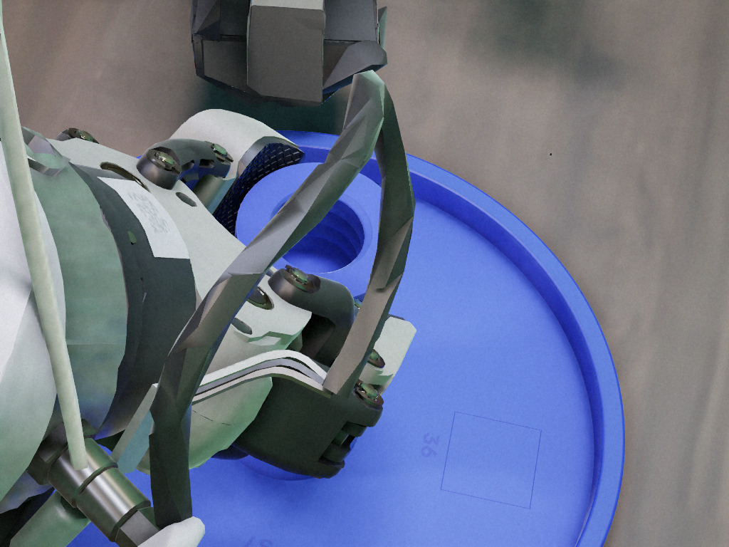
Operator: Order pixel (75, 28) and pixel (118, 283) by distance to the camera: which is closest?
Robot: Of pixel (118, 283) and pixel (75, 28), the one nearer the lens is pixel (118, 283).
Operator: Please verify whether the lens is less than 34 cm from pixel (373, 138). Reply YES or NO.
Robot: YES
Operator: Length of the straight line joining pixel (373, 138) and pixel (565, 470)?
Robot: The real-world distance between pixel (373, 138) and pixel (565, 470) is approximately 25.6 cm.
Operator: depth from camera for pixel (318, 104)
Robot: Pixel (318, 104) has a depth from the camera of 52.7 cm.
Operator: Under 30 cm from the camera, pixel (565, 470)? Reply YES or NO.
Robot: NO
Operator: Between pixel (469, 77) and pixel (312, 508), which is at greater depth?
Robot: Comparing how far pixel (469, 77) and pixel (312, 508) are from the camera, the farther is pixel (469, 77).
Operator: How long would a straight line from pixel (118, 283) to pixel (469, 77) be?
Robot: A straight line from pixel (118, 283) to pixel (469, 77) would be 32.0 cm long.
